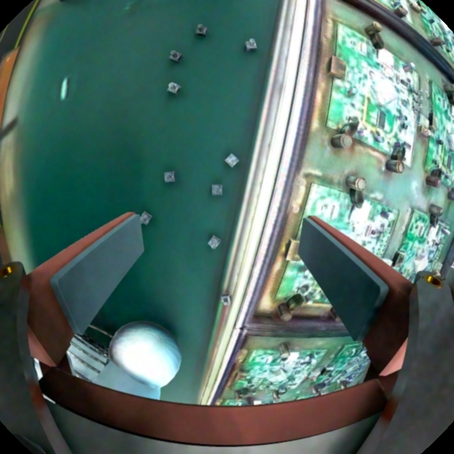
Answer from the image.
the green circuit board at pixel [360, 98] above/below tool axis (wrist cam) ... up: 90 mm
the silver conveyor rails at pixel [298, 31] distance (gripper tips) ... 144 mm
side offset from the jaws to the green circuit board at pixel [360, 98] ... right: 104 mm
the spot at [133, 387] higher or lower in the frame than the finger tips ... lower
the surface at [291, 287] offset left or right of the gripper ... right: 58 mm
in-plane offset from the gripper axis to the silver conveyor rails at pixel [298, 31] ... right: 52 mm / up: 132 mm
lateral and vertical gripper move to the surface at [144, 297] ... left: 67 mm / down: 74 mm
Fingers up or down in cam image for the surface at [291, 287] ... down
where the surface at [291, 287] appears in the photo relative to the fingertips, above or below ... below
